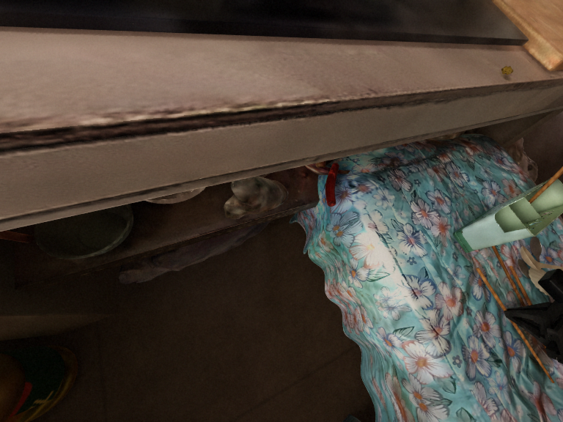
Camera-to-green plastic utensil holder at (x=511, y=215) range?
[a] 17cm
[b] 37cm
[b] 37cm
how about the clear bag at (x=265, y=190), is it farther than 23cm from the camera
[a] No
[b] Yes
[b] Yes
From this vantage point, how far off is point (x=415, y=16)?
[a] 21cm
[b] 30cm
[a] 21cm
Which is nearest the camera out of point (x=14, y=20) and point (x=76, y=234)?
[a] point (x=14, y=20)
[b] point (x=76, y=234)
[a] point (x=14, y=20)
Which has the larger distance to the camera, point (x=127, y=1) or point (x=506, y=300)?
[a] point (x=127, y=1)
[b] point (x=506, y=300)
[b] point (x=506, y=300)
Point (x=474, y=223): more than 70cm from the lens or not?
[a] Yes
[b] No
[b] No
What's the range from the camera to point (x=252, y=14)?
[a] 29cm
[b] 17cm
[b] 17cm
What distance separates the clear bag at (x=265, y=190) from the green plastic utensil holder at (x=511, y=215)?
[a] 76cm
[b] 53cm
[b] 53cm
